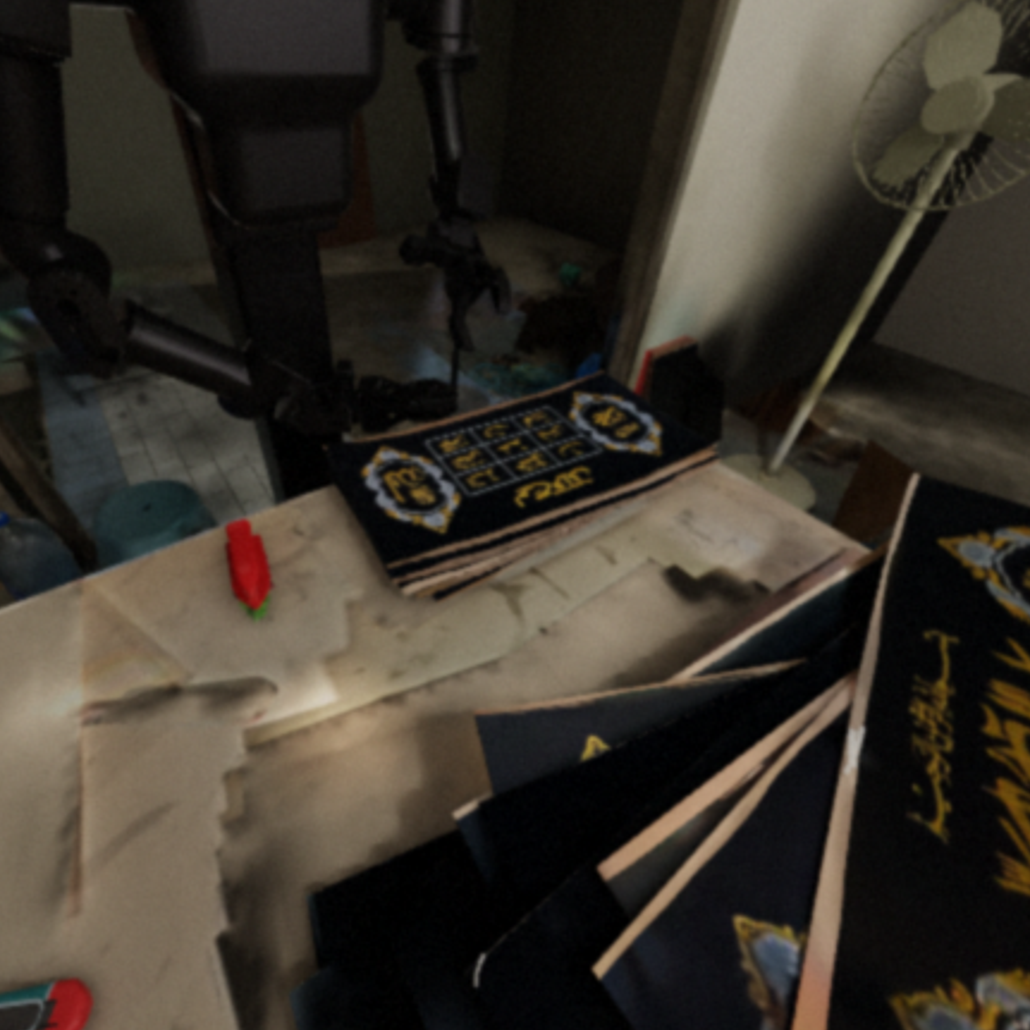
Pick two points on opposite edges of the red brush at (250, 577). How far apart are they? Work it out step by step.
Real size ≈ 12.6 cm
Edge pixels: (237, 521), (260, 618)
Size in the image = √((260 - 237)² + (618 - 521)²) = 100 px
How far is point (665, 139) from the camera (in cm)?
144.1
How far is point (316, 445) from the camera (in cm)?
108.5
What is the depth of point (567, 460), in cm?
79.3
